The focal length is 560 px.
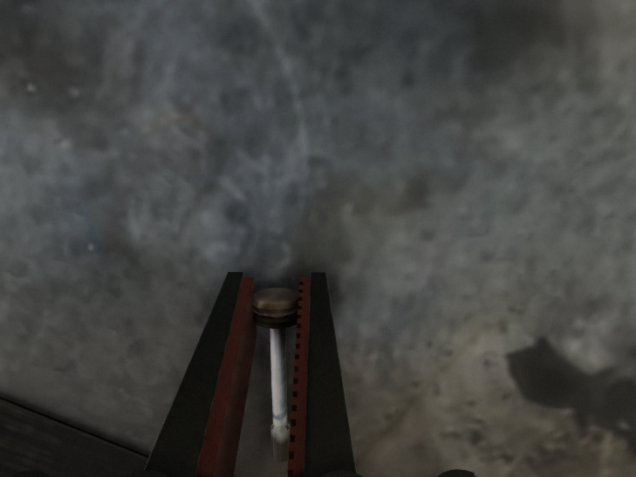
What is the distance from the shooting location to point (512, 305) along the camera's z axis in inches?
6.96

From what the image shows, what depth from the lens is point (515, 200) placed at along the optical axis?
0.170 m

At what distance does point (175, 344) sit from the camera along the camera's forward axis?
179 millimetres

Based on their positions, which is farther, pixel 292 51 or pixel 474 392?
pixel 474 392

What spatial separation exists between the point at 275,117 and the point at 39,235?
8.1cm

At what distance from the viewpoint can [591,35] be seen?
16.1 centimetres

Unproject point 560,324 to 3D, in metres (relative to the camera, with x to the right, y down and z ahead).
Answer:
(0.078, 0.028, 0.178)

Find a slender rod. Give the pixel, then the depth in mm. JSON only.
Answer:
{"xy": [277, 313], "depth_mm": 156}

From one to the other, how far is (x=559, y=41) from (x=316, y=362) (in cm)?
11.5

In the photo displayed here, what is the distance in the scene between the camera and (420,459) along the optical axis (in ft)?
0.616

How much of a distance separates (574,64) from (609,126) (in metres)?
0.021

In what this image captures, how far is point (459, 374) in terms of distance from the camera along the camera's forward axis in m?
0.182

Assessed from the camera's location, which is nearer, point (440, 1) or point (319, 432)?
point (319, 432)

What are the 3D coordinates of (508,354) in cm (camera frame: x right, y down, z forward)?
(6.1, 3.7, 18.0)

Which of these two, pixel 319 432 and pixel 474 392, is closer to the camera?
pixel 319 432

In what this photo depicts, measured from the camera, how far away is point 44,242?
0.172 m

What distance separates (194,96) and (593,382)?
15.6 centimetres

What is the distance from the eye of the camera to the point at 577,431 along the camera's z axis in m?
0.186
